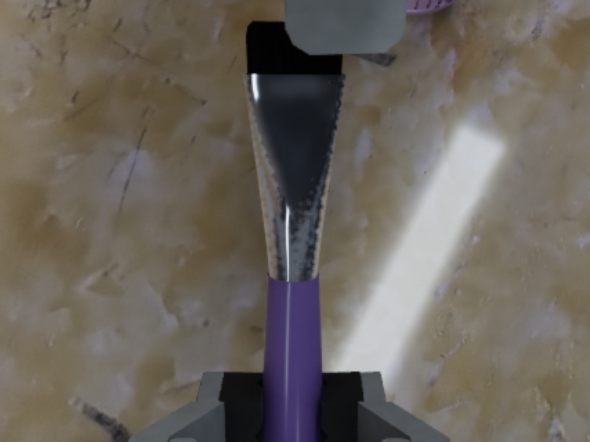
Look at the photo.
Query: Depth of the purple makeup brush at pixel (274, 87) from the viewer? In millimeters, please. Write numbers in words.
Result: One hundred seventy-one millimetres
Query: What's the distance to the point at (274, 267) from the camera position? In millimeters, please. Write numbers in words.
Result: One hundred eighty millimetres
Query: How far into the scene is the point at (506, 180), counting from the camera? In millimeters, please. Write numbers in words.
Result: Four hundred seventeen millimetres
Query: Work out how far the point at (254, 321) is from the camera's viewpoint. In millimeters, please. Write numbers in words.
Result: Three hundred ninety-eight millimetres
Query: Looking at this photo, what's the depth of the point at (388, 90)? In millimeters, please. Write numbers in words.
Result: Four hundred thirty millimetres
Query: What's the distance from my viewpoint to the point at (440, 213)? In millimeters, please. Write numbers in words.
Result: Four hundred twelve millimetres
